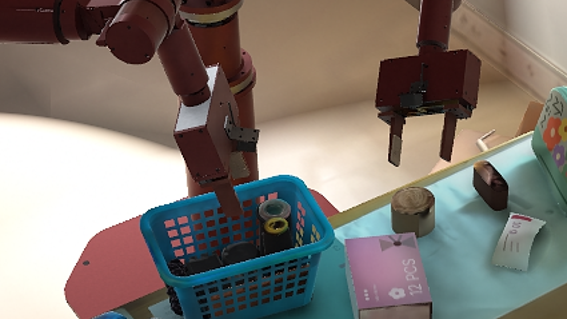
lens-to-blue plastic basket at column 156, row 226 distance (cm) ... 221
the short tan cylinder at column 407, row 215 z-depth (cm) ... 231
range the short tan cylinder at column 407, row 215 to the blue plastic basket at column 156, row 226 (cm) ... 36
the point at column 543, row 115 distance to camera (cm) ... 243
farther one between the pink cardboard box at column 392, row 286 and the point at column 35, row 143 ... point at column 35, row 143
